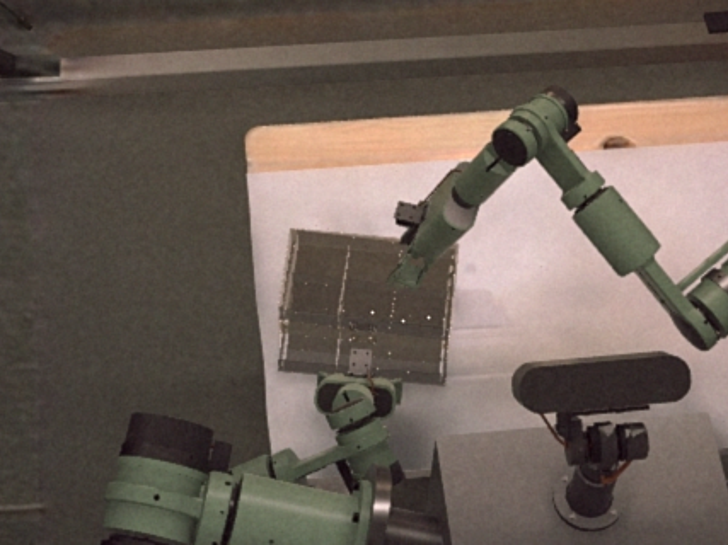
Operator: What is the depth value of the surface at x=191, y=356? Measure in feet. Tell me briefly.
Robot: About 10.4 ft from the camera.
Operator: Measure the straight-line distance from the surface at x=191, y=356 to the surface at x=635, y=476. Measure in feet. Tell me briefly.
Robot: Somewhere around 5.1 ft.
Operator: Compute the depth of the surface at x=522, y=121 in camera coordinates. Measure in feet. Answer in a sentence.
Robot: It's about 6.9 ft away.
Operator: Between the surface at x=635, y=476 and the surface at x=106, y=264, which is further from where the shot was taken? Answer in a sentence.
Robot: The surface at x=106, y=264 is deeper.
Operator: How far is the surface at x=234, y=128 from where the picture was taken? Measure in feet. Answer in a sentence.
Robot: The camera is 11.3 ft from the surface at x=234, y=128.
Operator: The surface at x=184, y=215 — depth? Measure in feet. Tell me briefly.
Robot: Roughly 10.9 ft.
